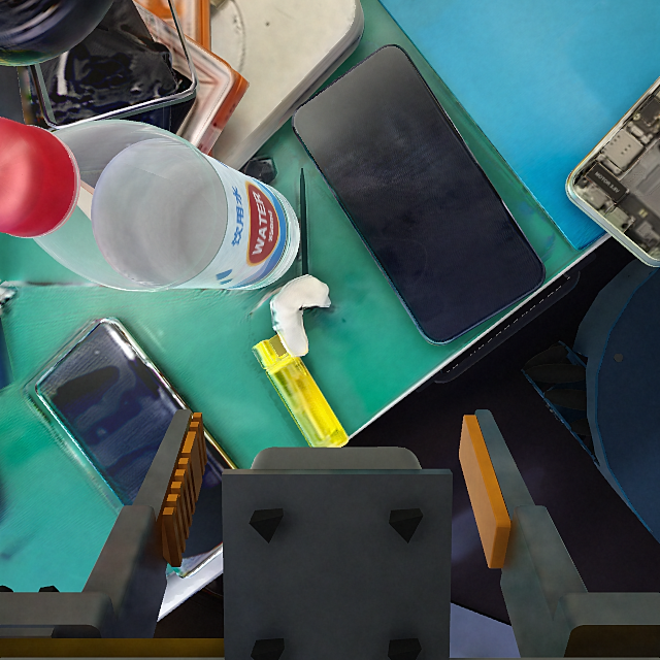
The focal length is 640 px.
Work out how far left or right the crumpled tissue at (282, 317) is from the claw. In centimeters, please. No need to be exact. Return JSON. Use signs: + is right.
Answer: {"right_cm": -3}
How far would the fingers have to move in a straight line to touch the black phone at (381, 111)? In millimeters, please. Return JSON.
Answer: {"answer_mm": 247}
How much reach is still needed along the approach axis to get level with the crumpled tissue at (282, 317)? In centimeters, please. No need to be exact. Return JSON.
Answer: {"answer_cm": 19}
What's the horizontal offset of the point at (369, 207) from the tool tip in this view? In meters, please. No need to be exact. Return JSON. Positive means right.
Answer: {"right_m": 0.02}
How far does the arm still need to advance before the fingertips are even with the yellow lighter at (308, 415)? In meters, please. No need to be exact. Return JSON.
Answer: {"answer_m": 0.17}
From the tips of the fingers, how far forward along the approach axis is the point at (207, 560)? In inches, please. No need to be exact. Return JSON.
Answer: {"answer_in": 6}
